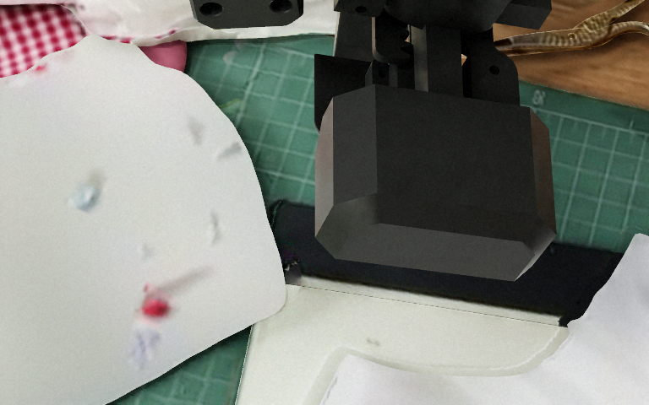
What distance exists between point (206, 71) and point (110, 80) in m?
0.04

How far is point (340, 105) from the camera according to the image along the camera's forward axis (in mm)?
484

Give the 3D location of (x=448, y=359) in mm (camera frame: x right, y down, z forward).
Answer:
(41, 52, 600)

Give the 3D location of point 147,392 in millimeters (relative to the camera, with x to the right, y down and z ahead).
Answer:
(-58, 63, 601)

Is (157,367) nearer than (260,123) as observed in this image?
Yes

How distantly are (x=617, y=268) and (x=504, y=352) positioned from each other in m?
0.05

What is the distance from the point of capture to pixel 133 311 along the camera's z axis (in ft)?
2.00

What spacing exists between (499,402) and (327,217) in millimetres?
141

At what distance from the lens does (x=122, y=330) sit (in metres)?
0.61

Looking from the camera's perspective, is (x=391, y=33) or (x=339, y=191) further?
(x=391, y=33)

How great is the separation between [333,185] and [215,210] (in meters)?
0.16

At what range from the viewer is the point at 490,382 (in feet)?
1.95

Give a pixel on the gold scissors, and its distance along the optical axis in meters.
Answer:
[594,29], 0.666 meters

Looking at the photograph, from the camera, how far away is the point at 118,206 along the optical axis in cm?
62.8

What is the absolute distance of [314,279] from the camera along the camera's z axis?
0.61 meters

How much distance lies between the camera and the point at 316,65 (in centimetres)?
51.8

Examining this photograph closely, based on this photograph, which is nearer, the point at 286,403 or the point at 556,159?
the point at 286,403

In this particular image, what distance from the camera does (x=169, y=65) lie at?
655 millimetres
